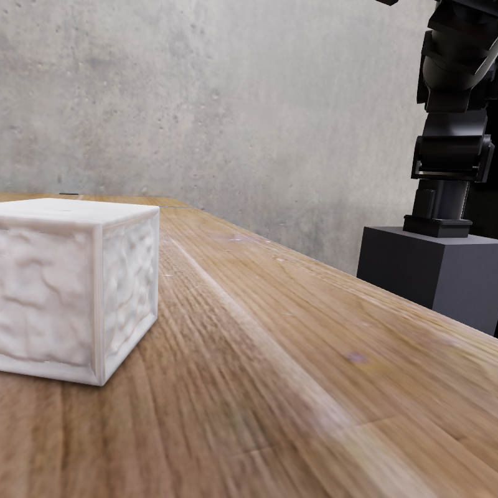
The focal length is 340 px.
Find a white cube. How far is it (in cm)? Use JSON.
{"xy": [3, 285], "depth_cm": 10.6}
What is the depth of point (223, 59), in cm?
85.1
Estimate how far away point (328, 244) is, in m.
1.067
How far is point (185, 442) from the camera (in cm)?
8.8
